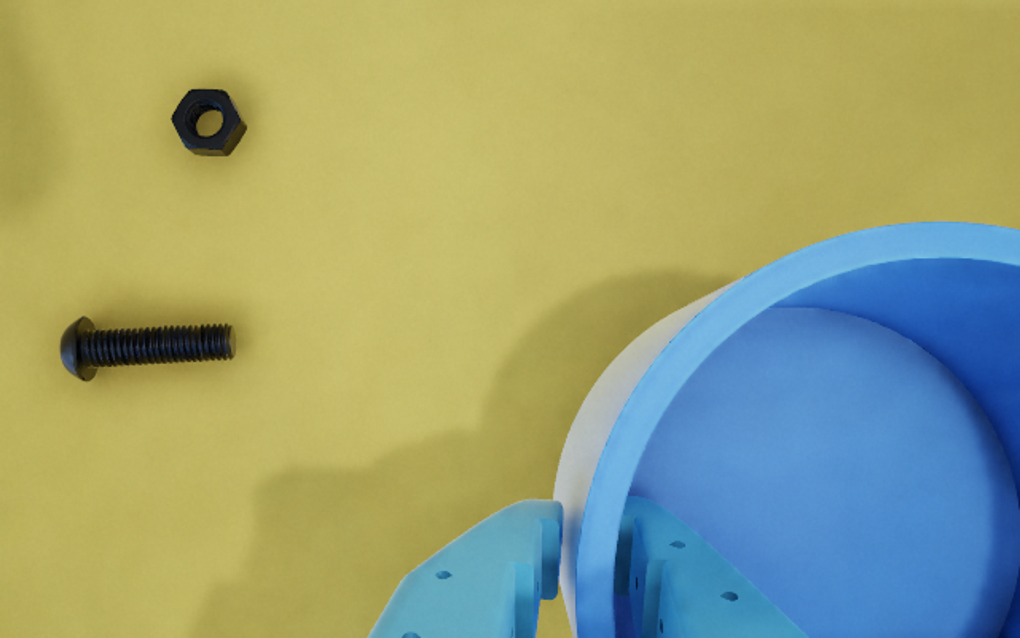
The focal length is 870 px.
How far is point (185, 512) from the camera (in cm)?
18.6
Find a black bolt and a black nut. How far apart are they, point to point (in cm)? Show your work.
Black bolt: pixel (99, 350), depth ≈ 17.8 cm
Black nut: pixel (227, 139), depth ≈ 18.7 cm
Offset in the image plane ≈ 5.1 cm
Depth offset = 18.7 - 17.8 = 0.9 cm
Straight-line distance = √(offset in the image plane² + depth offset²) = √(5.1² + 0.9²) = 5.2 cm
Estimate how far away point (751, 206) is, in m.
0.19
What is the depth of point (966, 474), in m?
0.14
